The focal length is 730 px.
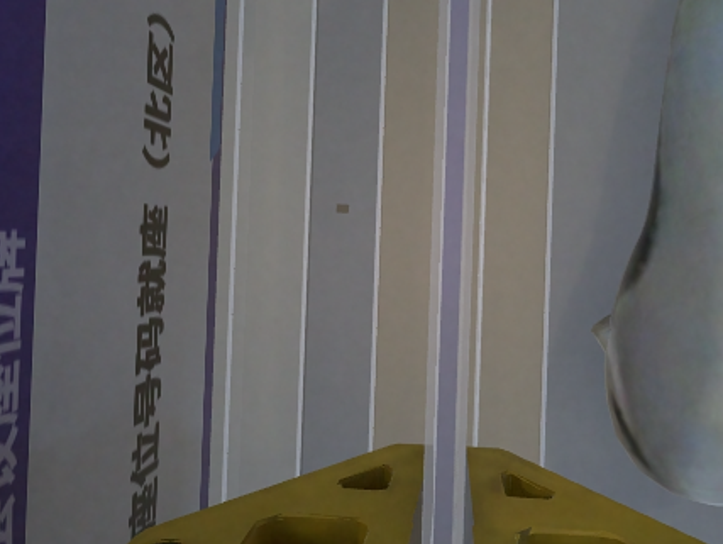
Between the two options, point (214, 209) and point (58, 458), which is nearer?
point (58, 458)

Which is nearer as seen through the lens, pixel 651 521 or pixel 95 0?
pixel 651 521

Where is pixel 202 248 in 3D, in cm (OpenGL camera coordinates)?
(-3.8, 0.6, -18.0)

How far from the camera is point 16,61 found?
10.4 centimetres

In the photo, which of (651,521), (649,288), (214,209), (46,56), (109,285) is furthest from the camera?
(214,209)

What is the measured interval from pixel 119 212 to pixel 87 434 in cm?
3.9

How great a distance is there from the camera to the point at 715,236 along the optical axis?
15.0 cm

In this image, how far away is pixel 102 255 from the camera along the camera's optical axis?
131 millimetres

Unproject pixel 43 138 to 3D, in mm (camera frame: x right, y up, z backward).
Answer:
(-47, 20, -111)

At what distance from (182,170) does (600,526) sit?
12.2cm

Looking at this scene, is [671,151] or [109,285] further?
[671,151]

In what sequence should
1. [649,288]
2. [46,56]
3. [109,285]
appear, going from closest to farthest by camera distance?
[46,56] < [109,285] < [649,288]

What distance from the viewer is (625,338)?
0.526 feet

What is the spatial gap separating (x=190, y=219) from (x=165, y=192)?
0.016 m

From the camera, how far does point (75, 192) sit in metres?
0.121

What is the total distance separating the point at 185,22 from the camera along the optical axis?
16.2 cm

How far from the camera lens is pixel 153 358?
0.508ft

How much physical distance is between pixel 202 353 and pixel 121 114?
69 mm

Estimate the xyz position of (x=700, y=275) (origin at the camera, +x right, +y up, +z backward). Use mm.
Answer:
(71, -1, -149)

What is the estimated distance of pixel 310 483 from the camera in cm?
8.1

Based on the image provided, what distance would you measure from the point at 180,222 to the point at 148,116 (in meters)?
0.028

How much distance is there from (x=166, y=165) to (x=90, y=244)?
35 millimetres

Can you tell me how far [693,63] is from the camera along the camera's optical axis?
0.525 ft
